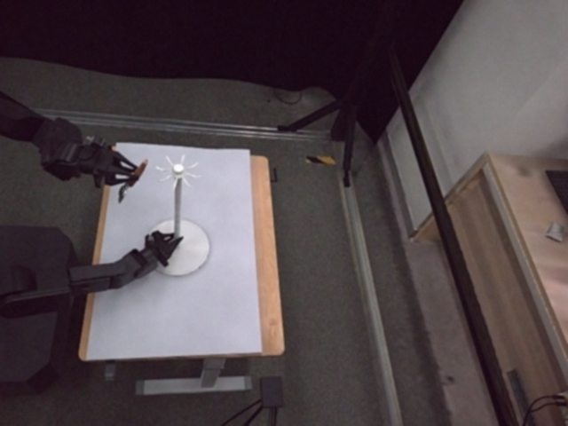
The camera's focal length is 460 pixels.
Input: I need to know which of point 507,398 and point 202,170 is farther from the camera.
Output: Point 202,170
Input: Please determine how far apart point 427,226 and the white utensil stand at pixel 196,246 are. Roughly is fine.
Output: About 134 cm
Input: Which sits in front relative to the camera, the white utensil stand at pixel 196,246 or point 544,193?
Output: The white utensil stand at pixel 196,246
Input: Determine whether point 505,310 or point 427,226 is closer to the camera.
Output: Point 505,310
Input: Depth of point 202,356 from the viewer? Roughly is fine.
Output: About 136 cm
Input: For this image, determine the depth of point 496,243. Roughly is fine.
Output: About 192 cm
